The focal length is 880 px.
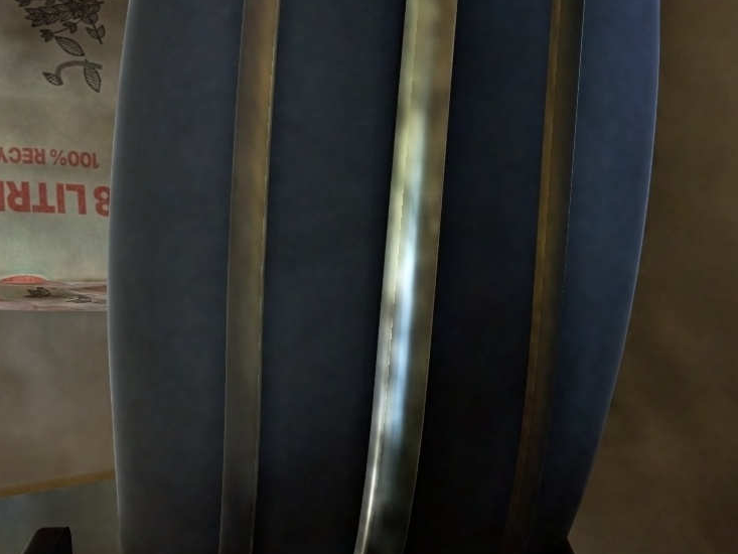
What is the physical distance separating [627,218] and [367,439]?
0.059m

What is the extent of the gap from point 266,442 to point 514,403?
0.040m

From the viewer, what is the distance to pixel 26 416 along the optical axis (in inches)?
39.29

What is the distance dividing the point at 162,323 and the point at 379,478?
0.132 feet

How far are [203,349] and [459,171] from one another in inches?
1.86

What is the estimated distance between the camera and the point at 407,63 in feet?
0.423

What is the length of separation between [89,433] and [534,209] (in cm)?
96.9

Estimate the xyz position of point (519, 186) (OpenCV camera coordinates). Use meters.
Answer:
(0.023, -0.014, 0.139)

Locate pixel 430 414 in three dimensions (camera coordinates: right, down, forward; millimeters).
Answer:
(9, 21, 137)

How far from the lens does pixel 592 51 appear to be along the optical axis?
14.6cm

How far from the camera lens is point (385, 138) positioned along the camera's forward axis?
0.133 meters

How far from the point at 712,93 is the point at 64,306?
0.819m

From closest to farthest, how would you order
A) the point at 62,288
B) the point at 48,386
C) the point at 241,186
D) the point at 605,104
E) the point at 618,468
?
the point at 241,186
the point at 605,104
the point at 618,468
the point at 62,288
the point at 48,386

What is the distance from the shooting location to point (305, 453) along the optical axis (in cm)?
13.4

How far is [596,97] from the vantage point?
14.6cm

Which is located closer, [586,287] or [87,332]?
[586,287]

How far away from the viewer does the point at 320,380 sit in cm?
13.2

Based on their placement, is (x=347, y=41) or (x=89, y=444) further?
(x=89, y=444)

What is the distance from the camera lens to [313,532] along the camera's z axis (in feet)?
0.455

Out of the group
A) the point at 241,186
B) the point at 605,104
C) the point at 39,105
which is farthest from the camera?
the point at 39,105

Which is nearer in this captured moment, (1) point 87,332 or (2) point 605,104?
(2) point 605,104

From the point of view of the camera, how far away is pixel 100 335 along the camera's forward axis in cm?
103.9

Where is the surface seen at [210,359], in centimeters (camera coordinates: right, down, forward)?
(-2.4, 1.2, 13.2)
